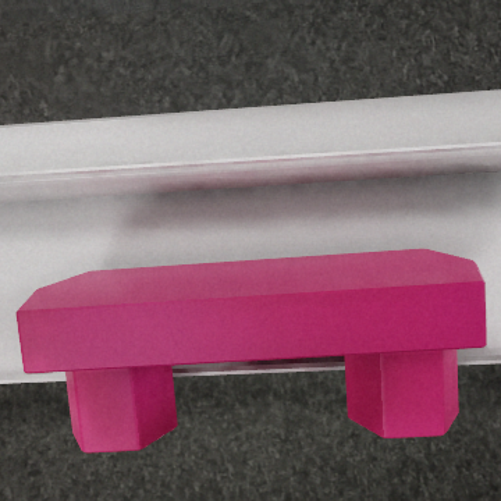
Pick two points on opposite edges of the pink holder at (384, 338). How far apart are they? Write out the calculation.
Real size ≈ 12.9 cm
Opposite edges: (22, 362), (487, 339)
Size in the image = sqrt((487 - 22)^2 + (362 - 339)^2) = 466 px
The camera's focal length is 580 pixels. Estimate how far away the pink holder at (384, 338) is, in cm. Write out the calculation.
Depth = focal length * real size / size in the image = 580 * 12.9 / 466 = 16.1 cm
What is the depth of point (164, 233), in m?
0.233
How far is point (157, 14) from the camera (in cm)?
100.7
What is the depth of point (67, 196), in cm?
23.6
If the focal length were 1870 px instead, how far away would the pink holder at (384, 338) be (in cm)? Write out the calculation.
Depth = focal length * real size / size in the image = 1870 * 12.9 / 466 = 51.8 cm
